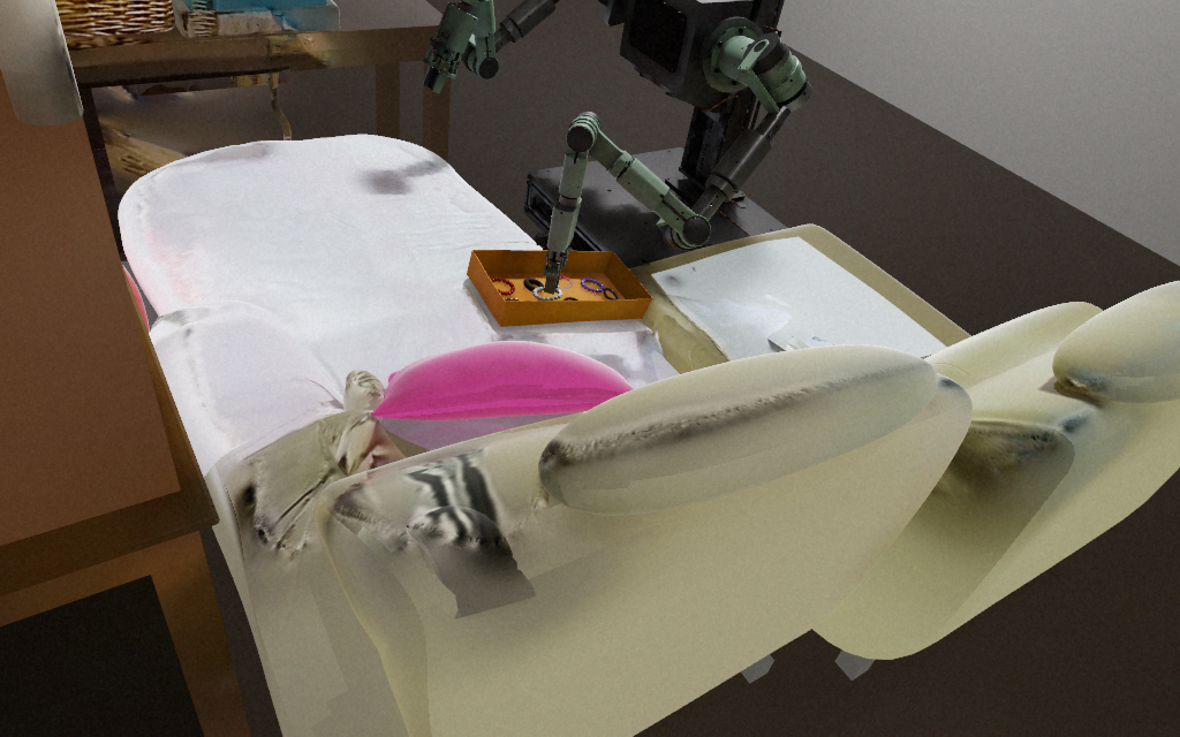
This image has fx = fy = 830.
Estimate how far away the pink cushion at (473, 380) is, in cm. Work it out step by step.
Physical size ≈ 35.3 cm
Edges: (388, 386), (616, 371)
Size in the image = sqrt((616 - 388)^2 + (386 - 371)^2) = 228 px
Depth = focal length * physical size / size in the image = 830 * 35.3 / 228 = 128.5 cm
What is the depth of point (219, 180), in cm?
204.5
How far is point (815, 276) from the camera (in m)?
2.087
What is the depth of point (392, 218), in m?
2.015
